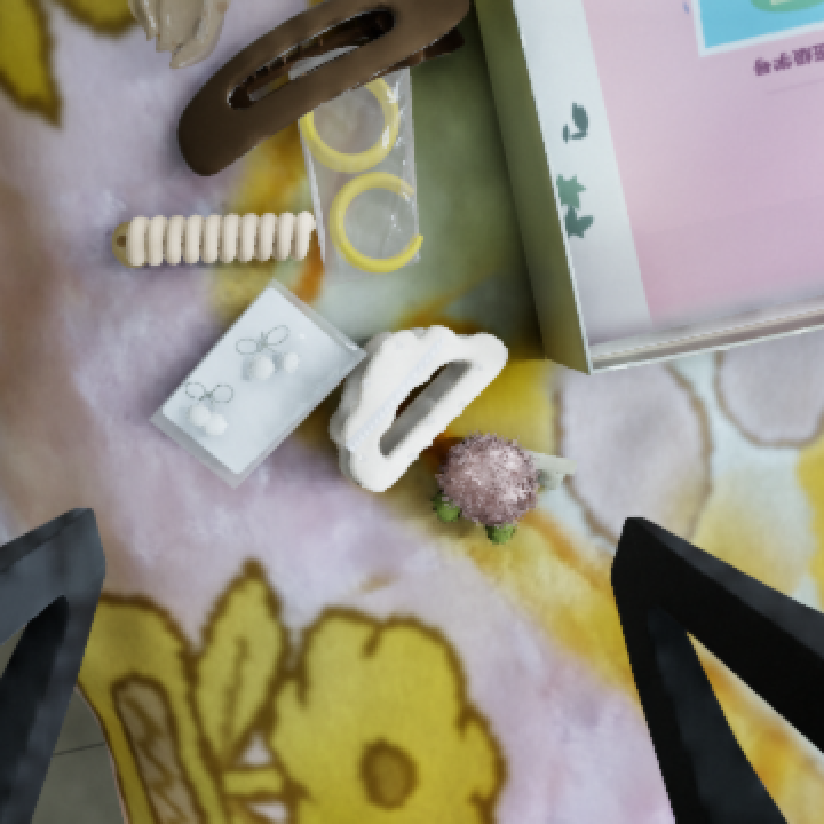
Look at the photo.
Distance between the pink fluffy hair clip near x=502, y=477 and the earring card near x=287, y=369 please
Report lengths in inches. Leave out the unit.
3.6
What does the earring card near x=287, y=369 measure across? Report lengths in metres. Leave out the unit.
0.044
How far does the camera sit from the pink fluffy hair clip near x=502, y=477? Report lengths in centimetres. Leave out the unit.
25.0
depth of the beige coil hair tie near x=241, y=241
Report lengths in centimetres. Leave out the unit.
23.8
